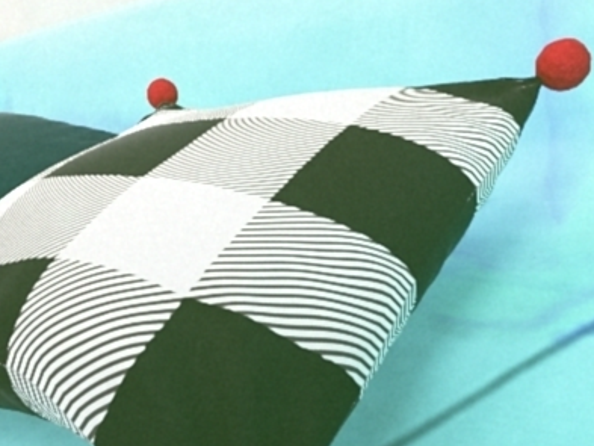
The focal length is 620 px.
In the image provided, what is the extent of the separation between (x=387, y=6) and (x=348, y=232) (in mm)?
403

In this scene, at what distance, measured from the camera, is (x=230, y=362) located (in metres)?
0.217

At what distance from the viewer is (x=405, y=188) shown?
302 mm

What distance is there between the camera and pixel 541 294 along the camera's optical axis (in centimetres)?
39.0

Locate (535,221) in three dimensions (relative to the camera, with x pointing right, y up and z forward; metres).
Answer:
(0.180, 0.000, 0.481)

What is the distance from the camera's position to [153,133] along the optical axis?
0.384 m

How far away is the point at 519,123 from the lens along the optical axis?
14.51 inches

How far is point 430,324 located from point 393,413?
0.083 meters

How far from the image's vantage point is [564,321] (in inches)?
14.17

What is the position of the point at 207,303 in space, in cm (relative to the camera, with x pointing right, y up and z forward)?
(-3.4, -3.1, 23.4)

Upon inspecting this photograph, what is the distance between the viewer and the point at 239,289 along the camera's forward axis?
239mm

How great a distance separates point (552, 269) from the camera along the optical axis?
41.3 cm

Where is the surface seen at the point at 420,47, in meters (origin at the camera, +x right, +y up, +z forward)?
(0.113, 0.160, 0.592)

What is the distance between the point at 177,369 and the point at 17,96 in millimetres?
964

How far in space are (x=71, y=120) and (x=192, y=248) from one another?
0.775 metres

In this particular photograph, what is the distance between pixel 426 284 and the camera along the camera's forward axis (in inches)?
11.44
